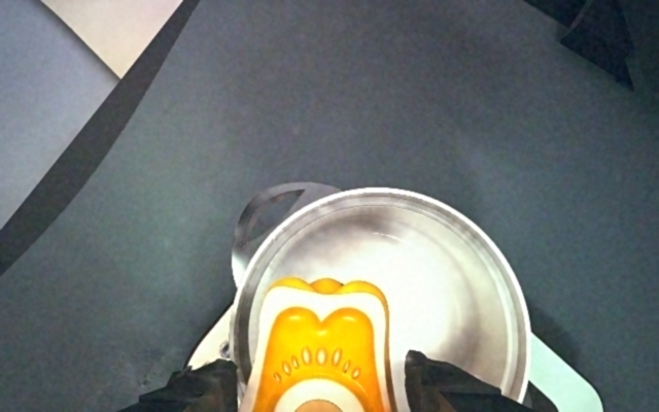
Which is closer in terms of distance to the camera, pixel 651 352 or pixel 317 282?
pixel 317 282

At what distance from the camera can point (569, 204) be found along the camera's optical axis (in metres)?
0.27

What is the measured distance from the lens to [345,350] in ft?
0.40

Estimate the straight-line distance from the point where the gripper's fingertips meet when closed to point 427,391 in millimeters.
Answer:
36

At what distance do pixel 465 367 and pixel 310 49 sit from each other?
0.687 ft

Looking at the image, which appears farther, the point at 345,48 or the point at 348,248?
the point at 345,48

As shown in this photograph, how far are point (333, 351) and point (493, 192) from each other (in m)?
0.19

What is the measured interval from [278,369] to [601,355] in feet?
0.73

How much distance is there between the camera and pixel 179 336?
258mm

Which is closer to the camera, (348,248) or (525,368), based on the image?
(525,368)

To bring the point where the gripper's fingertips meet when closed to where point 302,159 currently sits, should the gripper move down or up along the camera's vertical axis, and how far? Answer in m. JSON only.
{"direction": "up", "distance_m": 0.075}

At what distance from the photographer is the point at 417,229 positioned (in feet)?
0.72

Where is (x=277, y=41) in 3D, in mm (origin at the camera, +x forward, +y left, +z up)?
(286, 34, 107)

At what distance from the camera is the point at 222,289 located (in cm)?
26.2

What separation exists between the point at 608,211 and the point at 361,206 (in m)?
0.18

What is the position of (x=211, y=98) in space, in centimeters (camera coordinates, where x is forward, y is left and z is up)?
(28.0, 7.5, 6.9)

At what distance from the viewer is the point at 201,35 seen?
28.6 centimetres

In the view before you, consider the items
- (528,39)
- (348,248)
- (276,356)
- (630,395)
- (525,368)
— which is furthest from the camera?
(528,39)

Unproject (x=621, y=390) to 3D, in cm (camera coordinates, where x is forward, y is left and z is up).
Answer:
(25.3, -16.9, -10.7)

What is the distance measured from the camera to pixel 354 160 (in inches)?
10.79

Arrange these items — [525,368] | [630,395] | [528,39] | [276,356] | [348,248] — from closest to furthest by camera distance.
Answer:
[276,356] → [525,368] → [348,248] → [630,395] → [528,39]

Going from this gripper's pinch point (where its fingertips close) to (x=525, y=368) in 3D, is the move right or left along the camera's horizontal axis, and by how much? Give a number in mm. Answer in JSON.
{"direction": "right", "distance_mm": 77}

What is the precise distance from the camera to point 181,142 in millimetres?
276

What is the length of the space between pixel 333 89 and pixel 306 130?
0.03 m

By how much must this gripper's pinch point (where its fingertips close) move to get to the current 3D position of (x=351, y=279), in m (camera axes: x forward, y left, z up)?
(0.099, -0.014, 0.008)

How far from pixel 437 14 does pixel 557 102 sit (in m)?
0.10

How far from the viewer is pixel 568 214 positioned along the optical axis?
0.883 ft
